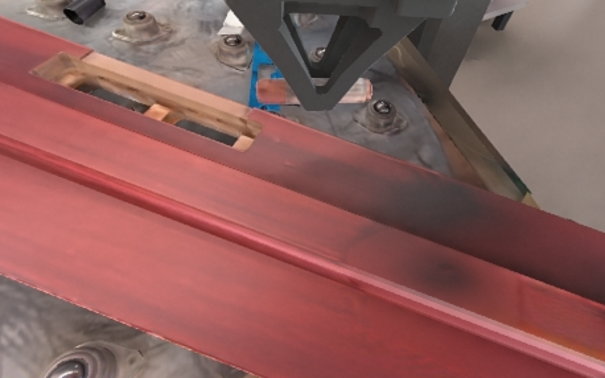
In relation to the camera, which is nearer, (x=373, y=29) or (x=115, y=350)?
(x=373, y=29)

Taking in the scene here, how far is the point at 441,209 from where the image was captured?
175 mm

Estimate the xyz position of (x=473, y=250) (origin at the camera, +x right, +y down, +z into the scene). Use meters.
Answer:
(0.096, 0.034, 0.163)

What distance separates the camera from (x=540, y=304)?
138 millimetres

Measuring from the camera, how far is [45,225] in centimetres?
17.8

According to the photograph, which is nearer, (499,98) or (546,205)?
(546,205)

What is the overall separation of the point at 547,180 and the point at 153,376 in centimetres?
156.9

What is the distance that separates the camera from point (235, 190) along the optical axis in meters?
0.17

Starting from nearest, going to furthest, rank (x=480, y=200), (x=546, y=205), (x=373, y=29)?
(x=373, y=29)
(x=480, y=200)
(x=546, y=205)

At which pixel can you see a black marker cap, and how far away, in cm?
[73,12], 31.9 cm

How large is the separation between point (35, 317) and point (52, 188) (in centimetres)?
6.6

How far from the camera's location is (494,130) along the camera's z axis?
1373mm

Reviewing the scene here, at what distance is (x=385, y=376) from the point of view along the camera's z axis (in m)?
0.14

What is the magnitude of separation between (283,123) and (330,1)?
118 millimetres

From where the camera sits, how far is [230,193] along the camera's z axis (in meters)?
0.17

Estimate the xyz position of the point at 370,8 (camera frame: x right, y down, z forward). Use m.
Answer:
(0.023, -0.060, 0.099)

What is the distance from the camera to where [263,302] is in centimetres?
15.6

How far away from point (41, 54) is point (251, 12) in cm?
20.5
